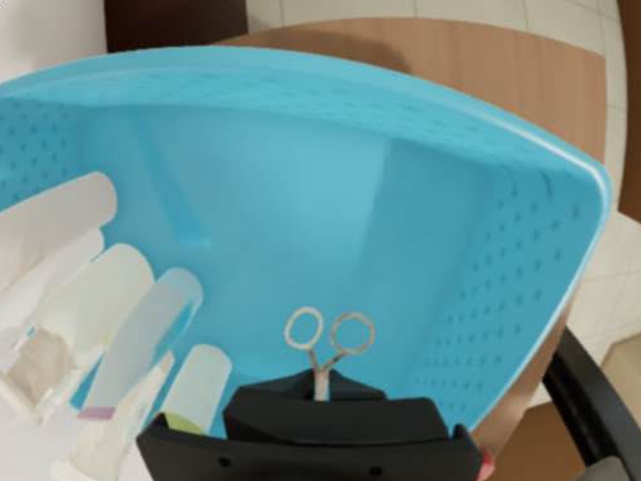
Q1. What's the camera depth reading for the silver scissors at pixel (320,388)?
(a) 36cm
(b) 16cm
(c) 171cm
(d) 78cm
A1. (b)

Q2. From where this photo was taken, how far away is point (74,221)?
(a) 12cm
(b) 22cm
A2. (a)

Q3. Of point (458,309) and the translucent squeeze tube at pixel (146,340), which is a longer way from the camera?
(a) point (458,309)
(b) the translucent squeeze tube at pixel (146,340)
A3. (a)

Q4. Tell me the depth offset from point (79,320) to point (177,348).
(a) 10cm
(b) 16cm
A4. (a)

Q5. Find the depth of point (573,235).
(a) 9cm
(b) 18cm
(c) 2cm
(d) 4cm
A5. (a)

